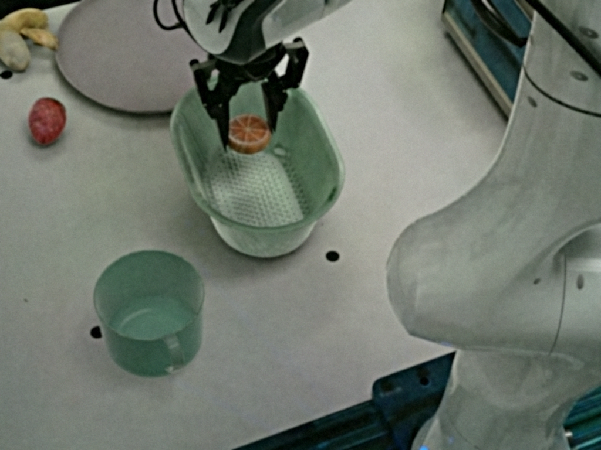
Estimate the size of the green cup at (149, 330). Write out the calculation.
Physical size ~ 14.1 cm
Edge pixels: (149, 249), (149, 377)
Apparent size = 377 - 249 = 128 px
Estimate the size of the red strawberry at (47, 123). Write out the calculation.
Physical size ~ 6.1 cm
Edge pixels: (47, 97), (47, 143)
Apparent size = 143 - 97 = 46 px
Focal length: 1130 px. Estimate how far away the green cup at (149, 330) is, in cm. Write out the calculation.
Distance = focal length * physical size / apparent size = 1130 * 14.1 / 128 = 124.5 cm
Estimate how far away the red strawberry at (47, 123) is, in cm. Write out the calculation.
Distance = focal length * physical size / apparent size = 1130 * 6.1 / 46 = 149.8 cm
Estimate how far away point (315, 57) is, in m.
1.588
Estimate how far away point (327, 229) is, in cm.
140.0
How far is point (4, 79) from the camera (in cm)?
153.6
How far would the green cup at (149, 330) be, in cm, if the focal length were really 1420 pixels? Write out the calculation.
Distance = focal length * physical size / apparent size = 1420 * 14.1 / 128 = 156.4 cm
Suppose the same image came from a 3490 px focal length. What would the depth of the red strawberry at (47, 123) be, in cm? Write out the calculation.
Distance = focal length * physical size / apparent size = 3490 * 6.1 / 46 = 462.8 cm
